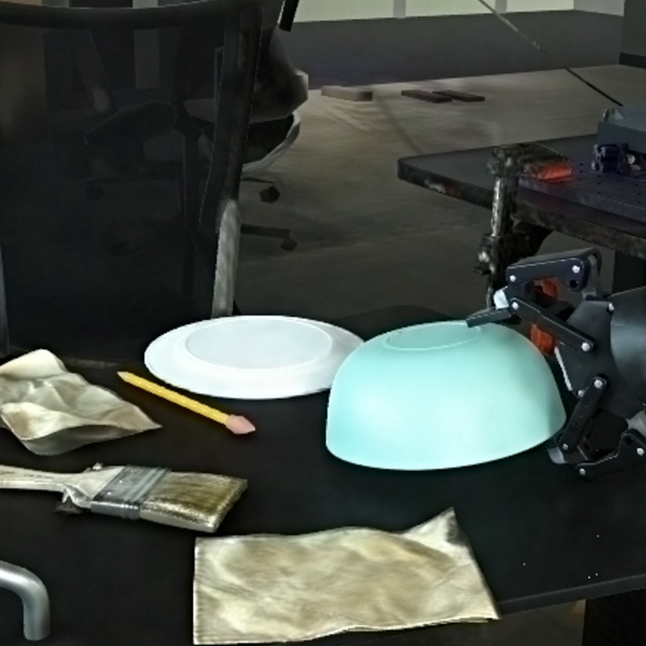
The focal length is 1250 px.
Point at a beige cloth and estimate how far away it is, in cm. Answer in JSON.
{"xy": [397, 568], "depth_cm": 73.6}
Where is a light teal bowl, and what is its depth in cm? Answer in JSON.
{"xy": [412, 409], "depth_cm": 82.0}
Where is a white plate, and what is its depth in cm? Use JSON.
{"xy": [238, 366], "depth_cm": 101.3}
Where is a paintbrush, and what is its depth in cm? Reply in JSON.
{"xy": [152, 494], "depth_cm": 79.5}
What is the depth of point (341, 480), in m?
0.852
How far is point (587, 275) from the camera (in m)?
0.797
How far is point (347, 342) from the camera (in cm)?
108.9
